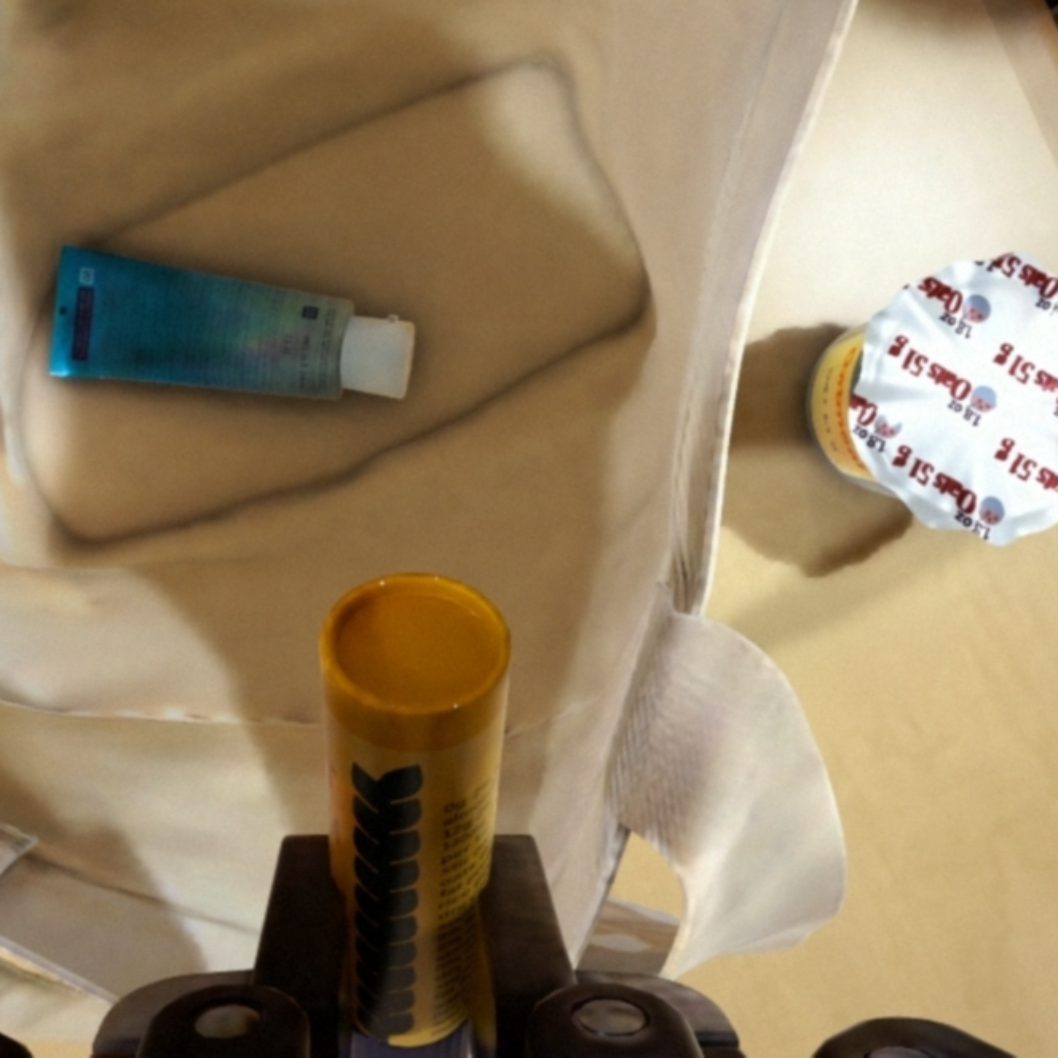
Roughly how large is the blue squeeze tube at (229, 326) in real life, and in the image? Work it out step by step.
Real size ≈ 12.2 cm
Opposite edges: (56, 310), (342, 337)
Size in pixels = √((342 - 56)² + (337 - 310)²) = 287 px
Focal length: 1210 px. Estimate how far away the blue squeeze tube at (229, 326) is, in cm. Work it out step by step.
Depth = focal length · real size / size in pixels = 1210 · 12.2 / 287 = 51.4 cm
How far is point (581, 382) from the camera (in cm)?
48.3
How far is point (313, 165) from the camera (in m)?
0.505
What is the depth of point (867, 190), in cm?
50.6
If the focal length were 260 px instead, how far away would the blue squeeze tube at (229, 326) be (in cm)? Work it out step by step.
Depth = focal length · real size / size in pixels = 260 · 12.2 / 287 = 11.1 cm
